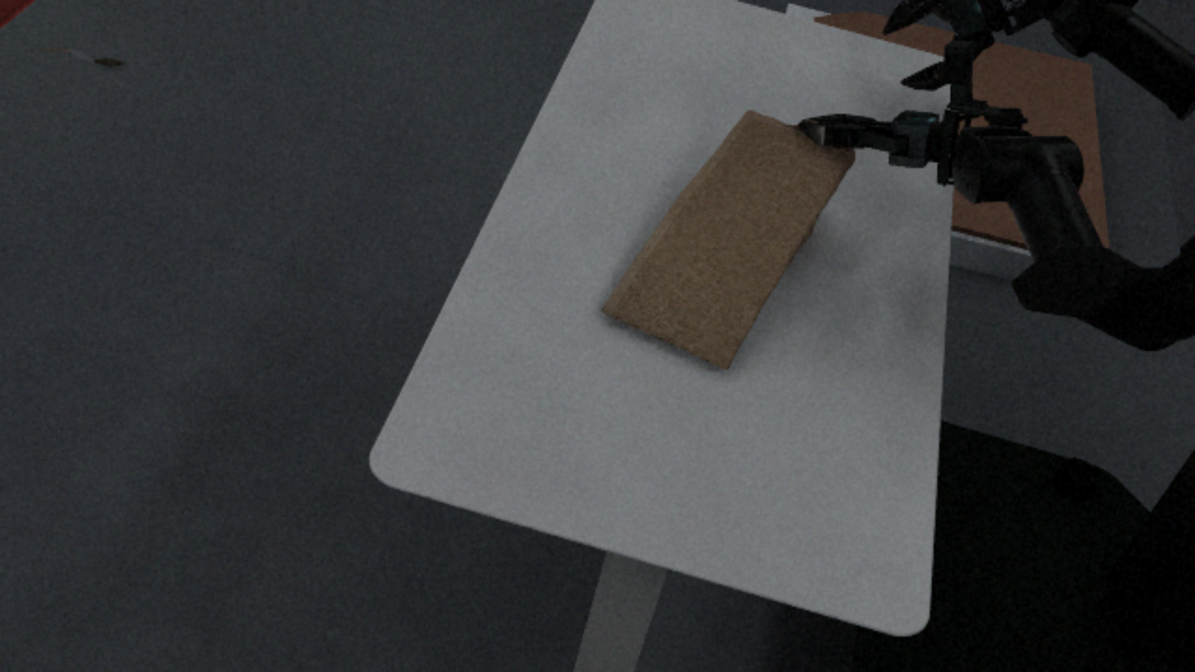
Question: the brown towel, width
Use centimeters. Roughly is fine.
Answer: 17 cm

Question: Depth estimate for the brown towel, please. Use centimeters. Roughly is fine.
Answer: 166 cm

